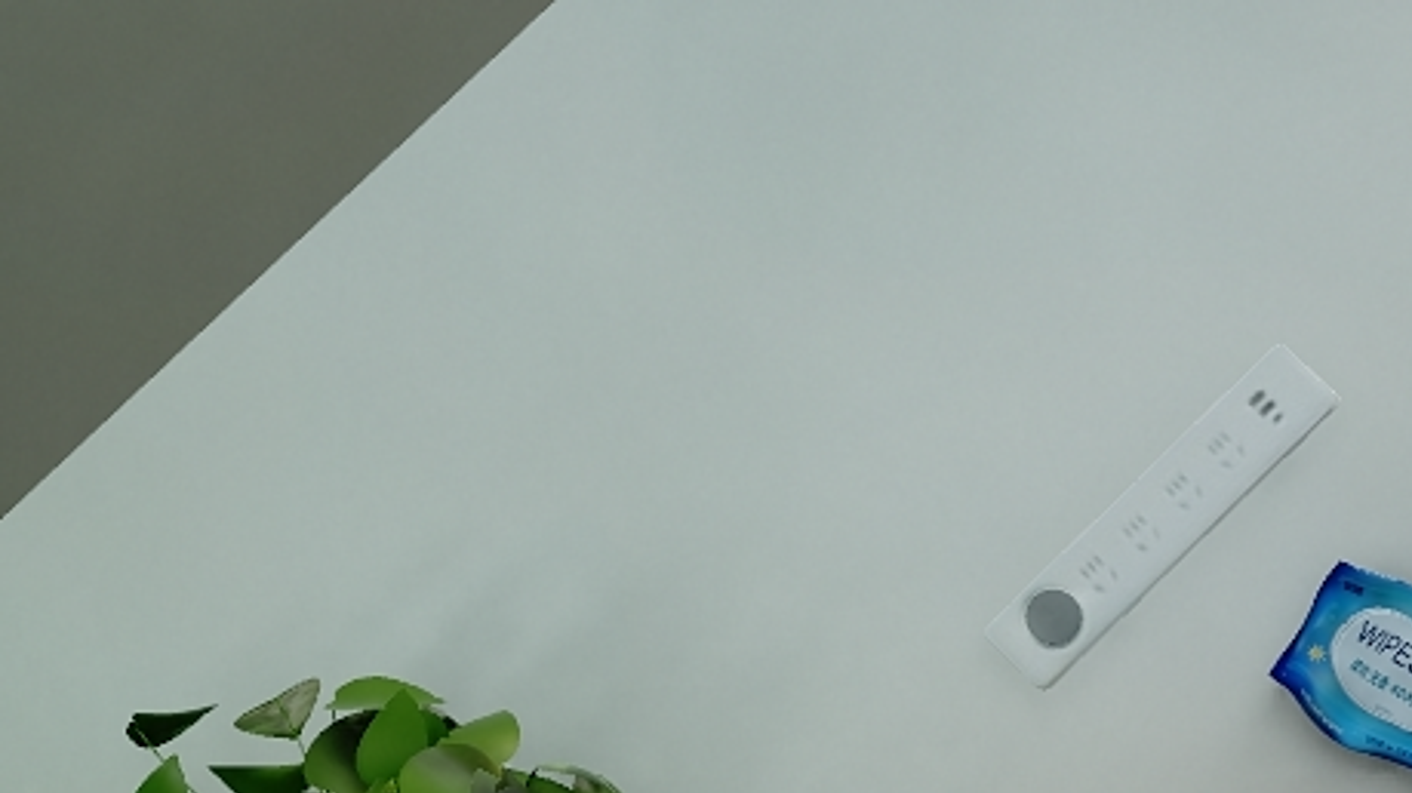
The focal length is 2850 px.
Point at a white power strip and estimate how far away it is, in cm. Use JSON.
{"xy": [1029, 637], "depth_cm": 199.6}
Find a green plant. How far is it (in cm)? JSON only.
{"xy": [413, 739], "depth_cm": 180.7}
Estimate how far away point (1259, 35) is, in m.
2.071
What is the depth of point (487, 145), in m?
2.119
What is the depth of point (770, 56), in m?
2.109
